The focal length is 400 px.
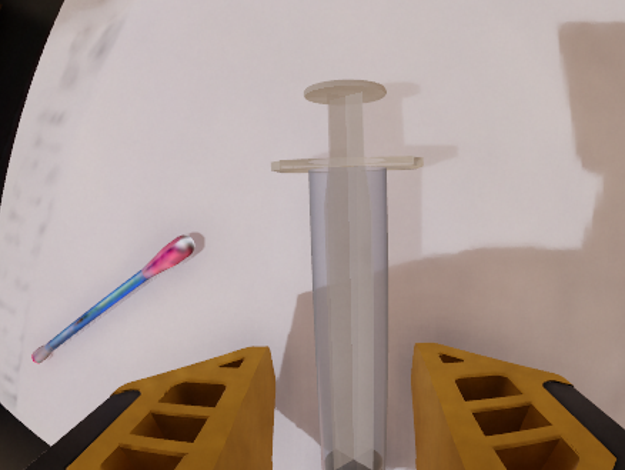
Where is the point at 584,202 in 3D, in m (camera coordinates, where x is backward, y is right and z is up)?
(-0.092, 0.075, 0.009)

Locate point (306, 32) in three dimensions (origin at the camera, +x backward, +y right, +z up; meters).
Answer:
(-0.097, -0.002, 0.054)

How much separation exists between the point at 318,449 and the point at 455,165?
0.089 meters

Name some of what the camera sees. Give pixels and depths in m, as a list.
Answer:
- blue cotton swab (181,246): 0.100 m
- clear plastic syringe (360,347): 0.085 m

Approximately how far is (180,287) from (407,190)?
67mm

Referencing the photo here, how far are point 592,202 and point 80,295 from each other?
155mm

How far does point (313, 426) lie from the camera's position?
106 millimetres

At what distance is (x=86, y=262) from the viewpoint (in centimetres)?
10.9

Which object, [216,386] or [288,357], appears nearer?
[216,386]

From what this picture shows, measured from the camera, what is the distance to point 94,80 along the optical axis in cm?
10.4

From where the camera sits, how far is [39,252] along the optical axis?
0.110 m

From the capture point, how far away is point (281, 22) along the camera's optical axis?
0.097m

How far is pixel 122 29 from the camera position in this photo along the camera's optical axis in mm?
101

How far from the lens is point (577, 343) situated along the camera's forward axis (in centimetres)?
9.6

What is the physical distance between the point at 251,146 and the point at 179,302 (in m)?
0.047

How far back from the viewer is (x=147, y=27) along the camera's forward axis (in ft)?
0.330

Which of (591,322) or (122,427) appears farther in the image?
(591,322)

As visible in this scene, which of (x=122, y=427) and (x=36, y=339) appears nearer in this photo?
(x=122, y=427)
